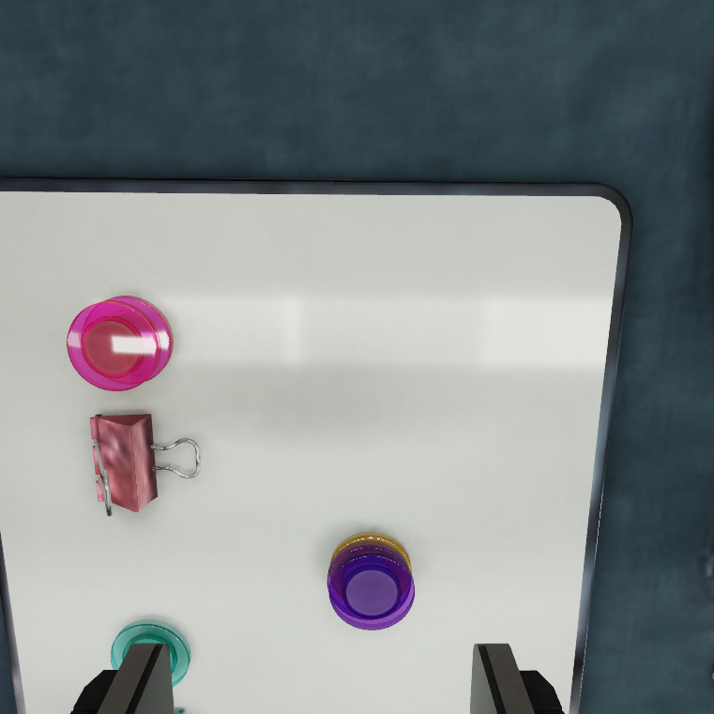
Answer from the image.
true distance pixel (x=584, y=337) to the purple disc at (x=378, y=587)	0.113 metres
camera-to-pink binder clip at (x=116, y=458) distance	0.241 metres
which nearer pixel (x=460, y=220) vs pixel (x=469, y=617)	pixel (x=460, y=220)
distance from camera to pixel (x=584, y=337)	0.240 metres
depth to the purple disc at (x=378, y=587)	0.241 metres
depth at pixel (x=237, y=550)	0.260 metres
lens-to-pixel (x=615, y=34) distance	0.223 metres
